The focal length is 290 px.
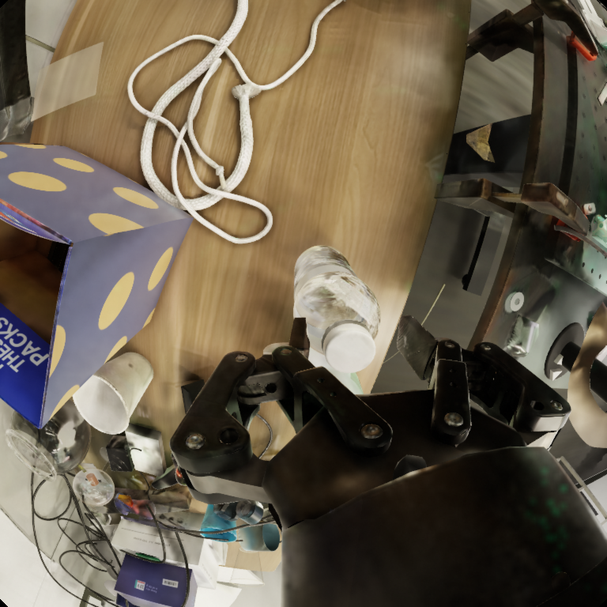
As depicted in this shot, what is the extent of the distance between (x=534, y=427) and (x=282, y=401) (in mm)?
104

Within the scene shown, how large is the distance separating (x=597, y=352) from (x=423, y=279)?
86.6 cm

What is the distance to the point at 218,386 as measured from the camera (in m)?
0.098

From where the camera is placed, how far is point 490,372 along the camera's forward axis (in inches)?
4.80

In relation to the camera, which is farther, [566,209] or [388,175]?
[388,175]

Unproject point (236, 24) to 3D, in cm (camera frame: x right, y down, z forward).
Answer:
(-7.7, -32.3, 22.1)

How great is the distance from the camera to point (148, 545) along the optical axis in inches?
16.45

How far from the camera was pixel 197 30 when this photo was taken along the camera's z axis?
9.14 inches

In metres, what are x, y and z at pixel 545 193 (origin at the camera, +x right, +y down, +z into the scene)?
(0.183, -0.083, 0.156)

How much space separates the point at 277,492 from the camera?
62 millimetres

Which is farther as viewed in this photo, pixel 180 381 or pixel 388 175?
pixel 180 381

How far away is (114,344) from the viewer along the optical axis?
0.834 ft

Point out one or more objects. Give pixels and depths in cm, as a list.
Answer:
- thin white rope [190,129]: 27.2 cm
- translucent strip [51,92]: 23.0 cm
- thick white rope [163,100]: 25.5 cm

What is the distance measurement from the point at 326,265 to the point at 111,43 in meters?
0.428

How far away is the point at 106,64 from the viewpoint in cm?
23.2

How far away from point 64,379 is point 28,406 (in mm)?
52

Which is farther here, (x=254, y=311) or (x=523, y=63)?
(x=523, y=63)

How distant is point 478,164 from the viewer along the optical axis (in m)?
0.398
